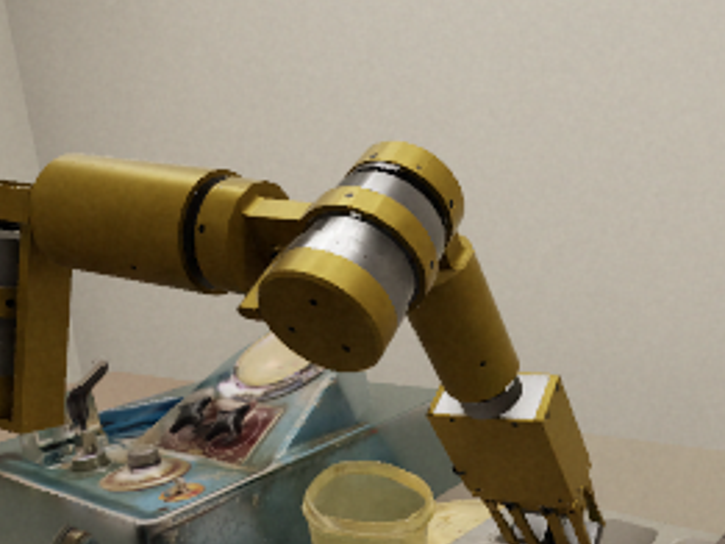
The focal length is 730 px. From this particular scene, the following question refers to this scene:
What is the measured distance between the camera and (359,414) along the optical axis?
0.864 m

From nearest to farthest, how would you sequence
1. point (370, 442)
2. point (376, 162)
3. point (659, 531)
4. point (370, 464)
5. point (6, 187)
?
point (376, 162) < point (6, 187) < point (659, 531) < point (370, 464) < point (370, 442)

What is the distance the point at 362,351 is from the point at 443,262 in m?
0.086

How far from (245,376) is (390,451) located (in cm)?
19.6

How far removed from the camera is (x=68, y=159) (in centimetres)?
42.7

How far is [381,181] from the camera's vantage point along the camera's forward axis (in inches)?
13.69

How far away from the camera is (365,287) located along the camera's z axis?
310 millimetres

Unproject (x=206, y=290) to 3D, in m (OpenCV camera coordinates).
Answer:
(-0.080, 0.010, 0.394)

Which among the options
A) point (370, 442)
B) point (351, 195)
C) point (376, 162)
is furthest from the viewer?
point (370, 442)

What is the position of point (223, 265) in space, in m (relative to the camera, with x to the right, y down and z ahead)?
(-0.066, -0.002, 0.366)

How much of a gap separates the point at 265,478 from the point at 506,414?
0.341 metres

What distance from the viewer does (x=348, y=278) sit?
30.8 cm

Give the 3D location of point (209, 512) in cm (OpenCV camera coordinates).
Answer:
(-13.7, 21.7, 65.8)

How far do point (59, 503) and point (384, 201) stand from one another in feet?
1.831

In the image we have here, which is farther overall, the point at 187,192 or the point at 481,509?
the point at 481,509

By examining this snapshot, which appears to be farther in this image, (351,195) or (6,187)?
(6,187)

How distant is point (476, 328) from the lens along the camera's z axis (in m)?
0.402

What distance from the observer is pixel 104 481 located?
741 mm

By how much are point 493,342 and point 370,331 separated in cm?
12.4

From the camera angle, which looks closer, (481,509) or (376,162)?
(376,162)

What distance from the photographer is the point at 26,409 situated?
45.4cm

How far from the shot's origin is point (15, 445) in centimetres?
92.2

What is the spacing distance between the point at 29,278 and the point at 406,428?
510mm
